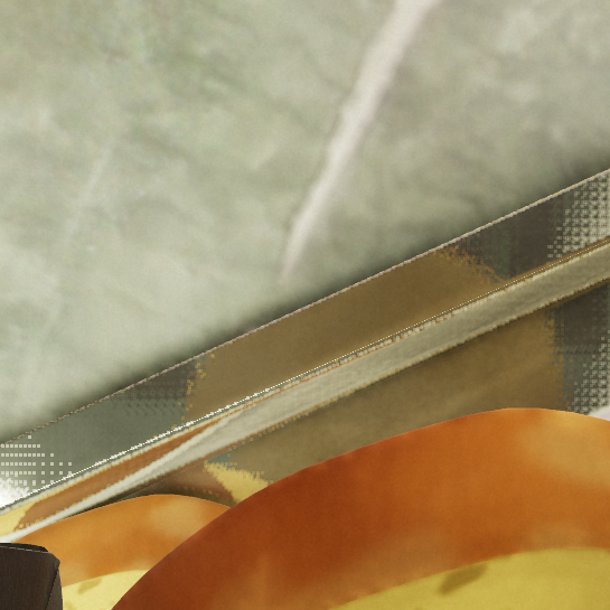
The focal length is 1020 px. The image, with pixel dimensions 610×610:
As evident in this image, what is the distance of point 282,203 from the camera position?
0.172 metres

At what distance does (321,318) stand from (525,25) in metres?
0.058

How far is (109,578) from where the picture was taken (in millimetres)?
164

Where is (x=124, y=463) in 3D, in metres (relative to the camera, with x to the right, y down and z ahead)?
(-0.030, 0.026, 0.172)

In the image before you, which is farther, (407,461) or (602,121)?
(602,121)

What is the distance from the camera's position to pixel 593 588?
0.270 feet

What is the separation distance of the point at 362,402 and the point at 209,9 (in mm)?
71

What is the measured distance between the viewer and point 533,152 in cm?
16.8

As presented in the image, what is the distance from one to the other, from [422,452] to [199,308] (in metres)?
0.086

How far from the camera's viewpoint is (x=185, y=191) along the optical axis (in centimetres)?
17.3

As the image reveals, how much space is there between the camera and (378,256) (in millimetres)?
173

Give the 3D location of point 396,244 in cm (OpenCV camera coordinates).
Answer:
(1.6, -1.0, 17.3)

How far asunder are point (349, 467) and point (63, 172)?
0.311 feet

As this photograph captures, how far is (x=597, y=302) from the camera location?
17.1cm

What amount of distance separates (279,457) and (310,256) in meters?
0.036

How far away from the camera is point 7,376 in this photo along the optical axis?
0.600 feet

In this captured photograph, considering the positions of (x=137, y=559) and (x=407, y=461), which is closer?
(x=407, y=461)

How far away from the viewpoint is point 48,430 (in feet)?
0.561

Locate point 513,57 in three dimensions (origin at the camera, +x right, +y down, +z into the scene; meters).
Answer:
(0.034, -0.041, 0.164)

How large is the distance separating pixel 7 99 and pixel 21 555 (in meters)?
0.094
